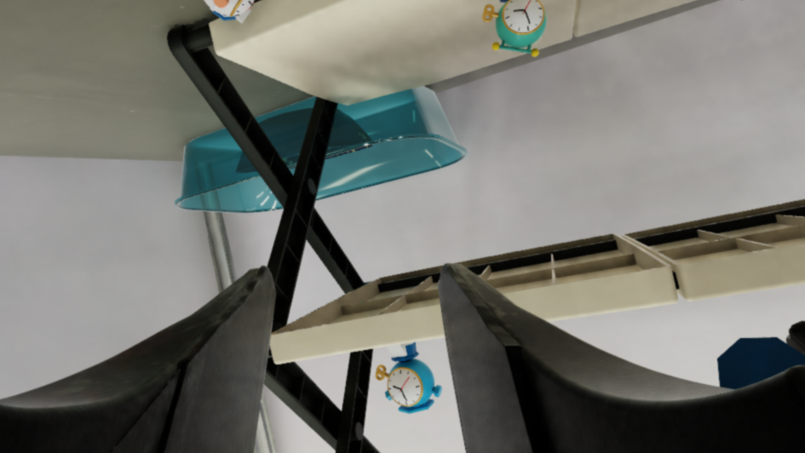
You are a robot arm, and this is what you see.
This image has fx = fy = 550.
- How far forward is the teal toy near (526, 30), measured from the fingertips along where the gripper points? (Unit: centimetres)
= 20.1
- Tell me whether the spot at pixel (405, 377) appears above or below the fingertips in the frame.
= Below
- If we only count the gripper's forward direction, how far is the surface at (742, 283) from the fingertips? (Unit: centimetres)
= 5.6
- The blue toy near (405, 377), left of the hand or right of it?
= right
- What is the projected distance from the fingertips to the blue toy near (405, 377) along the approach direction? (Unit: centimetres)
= 5.7
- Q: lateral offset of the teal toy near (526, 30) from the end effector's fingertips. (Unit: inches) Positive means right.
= +3.9
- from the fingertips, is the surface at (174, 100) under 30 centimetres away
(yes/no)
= No
